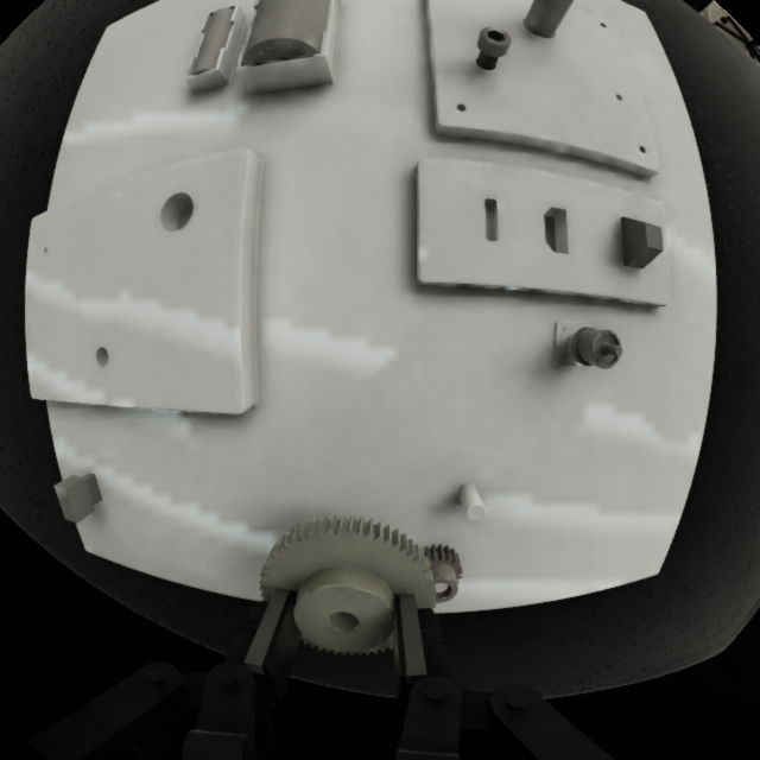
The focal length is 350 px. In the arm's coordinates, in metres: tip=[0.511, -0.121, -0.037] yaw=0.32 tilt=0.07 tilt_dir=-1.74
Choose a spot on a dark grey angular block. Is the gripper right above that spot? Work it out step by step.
Dark grey angular block: pixel (648, 244)
Where the gripper would land: (357, 539)
Offset right in the image ≈ 0.113 m
Offset up in the image ≈ 0.130 m
Image right, in the arm's axes = (cos(yaw), sin(yaw)) = (cos(0.32), sin(0.32)) = (0.949, 0.315)
Image up, in the arm's axes = (-sin(yaw), cos(yaw)) = (-0.315, 0.949)
Move = offset right × image right + offset up × image up = 0.113 × (0.949, 0.315) + 0.130 × (-0.315, 0.949) = (0.066, 0.159) m
Goal = tip + move = (0.511, -0.121) + (0.066, 0.159) = (0.577, 0.038) m
Length of the move = √(0.066² + 0.159²) = 0.172 m
Lined up (within 0.02 m)? 0.172 ≥ 0.02, so no
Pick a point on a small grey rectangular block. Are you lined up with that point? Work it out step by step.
Small grey rectangular block: pixel (80, 491)
Where the gripper would land: (357, 539)
Offset right in the image ≈ -0.152 m
Offset up in the image ≈ 0.016 m
Image right, in the arm's axes = (cos(yaw), sin(yaw)) = (cos(0.32), sin(0.32)) = (0.949, 0.315)
Image up, in the arm's axes = (-sin(yaw), cos(yaw)) = (-0.315, 0.949)
Move = offset right × image right + offset up × image up = -0.152 × (0.949, 0.315) + 0.016 × (-0.315, 0.949) = (-0.149, -0.033) m
Goal = tip + move = (0.511, -0.121) + (-0.149, -0.033) = (0.362, -0.154) m
Length of the move = √((-0.149)² + (-0.033)²) = 0.153 m
Lined up (within 0.02 m)? 0.153 ≥ 0.02, so no
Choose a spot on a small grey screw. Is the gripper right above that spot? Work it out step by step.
Small grey screw: pixel (499, 42)
Where the gripper would land: (357, 539)
Offset right in the image ≈ 0.058 m
Offset up in the image ≈ 0.210 m
Image right, in the arm's axes = (cos(yaw), sin(yaw)) = (cos(0.32), sin(0.32)) = (0.949, 0.315)
Image up, in the arm's axes = (-sin(yaw), cos(yaw)) = (-0.315, 0.949)
Move = offset right × image right + offset up × image up = 0.058 × (0.949, 0.315) + 0.210 × (-0.315, 0.949) = (-0.011, 0.218) m
Goal = tip + move = (0.511, -0.121) + (-0.011, 0.218) = (0.500, 0.097) m
Length of the move = √((-0.011)² + 0.218²) = 0.218 m
Lined up (within 0.02 m)? 0.218 ≥ 0.02, so no
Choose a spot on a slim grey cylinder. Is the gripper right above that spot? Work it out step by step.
Slim grey cylinder: pixel (207, 56)
Where the gripper would land: (357, 539)
Offset right in the image ≈ -0.069 m
Offset up in the image ≈ 0.228 m
Image right, in the arm's axes = (cos(yaw), sin(yaw)) = (cos(0.32), sin(0.32)) = (0.949, 0.315)
Image up, in the arm's axes = (-sin(yaw), cos(yaw)) = (-0.315, 0.949)
Move = offset right × image right + offset up × image up = -0.069 × (0.949, 0.315) + 0.228 × (-0.315, 0.949) = (-0.137, 0.195) m
Goal = tip + move = (0.511, -0.121) + (-0.137, 0.195) = (0.374, 0.074) m
Length of the move = √((-0.137)² + 0.195²) = 0.238 m
Lined up (within 0.02 m)? 0.238 ≥ 0.02, so no
